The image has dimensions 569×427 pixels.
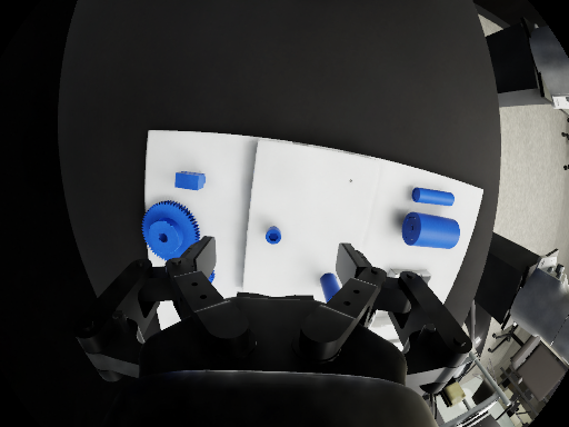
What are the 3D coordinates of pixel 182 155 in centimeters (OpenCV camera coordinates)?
(-9.3, -5.4, 18.6)

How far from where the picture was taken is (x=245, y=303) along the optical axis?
0.077 metres

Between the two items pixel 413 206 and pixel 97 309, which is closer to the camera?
pixel 97 309

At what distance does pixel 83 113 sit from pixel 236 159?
0.699 ft

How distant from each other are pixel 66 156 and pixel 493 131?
55.9cm

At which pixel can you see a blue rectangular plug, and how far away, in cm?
(191, 182), 16.7 cm

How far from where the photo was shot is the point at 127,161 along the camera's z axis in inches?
7.54

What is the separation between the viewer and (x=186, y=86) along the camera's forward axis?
175 mm

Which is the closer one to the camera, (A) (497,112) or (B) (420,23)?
(B) (420,23)

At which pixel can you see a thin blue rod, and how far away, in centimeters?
[426, 196], 18.5 centimeters

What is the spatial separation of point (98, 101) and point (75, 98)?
0.053m

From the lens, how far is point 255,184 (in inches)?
7.13

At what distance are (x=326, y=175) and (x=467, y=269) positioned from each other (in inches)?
10.20

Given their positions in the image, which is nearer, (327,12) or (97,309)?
(97,309)

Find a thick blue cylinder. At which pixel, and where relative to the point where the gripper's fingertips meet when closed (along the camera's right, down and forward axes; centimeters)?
[433, 229], offset (14.5, -1.0, 2.4)

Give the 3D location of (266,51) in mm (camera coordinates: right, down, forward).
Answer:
(-17, -150, 169)

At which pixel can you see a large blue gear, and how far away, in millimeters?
(171, 221), 187 millimeters

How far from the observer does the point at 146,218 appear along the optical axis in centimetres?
19.1

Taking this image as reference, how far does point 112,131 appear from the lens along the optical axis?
182 millimetres

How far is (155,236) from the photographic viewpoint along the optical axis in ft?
0.606

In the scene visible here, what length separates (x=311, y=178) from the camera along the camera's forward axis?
0.593 feet
